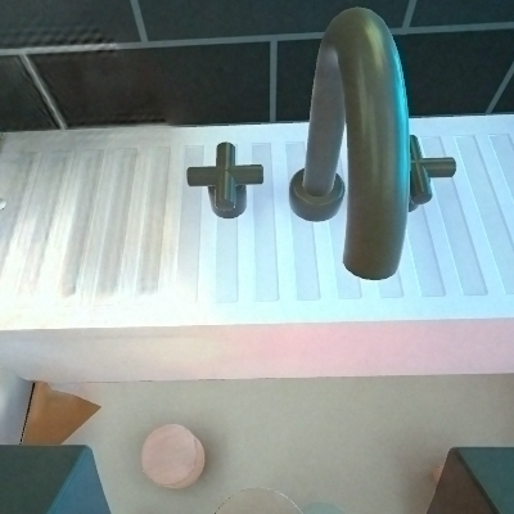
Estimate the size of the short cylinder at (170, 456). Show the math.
Real size ≈ 3.3 cm
Edges: (141, 456), (204, 456)
Size in the image = 204 − 141 = 63 px
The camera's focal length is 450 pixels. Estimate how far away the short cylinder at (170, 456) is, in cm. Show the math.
Distance from the camera = focal length × real size / size in the image = 450 × 3.3 / 63 = 23.6 cm
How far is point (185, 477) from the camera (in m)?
0.217
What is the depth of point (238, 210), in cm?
21.1
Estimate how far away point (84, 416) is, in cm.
26.2
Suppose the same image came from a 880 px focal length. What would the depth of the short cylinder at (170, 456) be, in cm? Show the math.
Distance from the camera = focal length × real size / size in the image = 880 × 3.3 / 63 = 46.1 cm
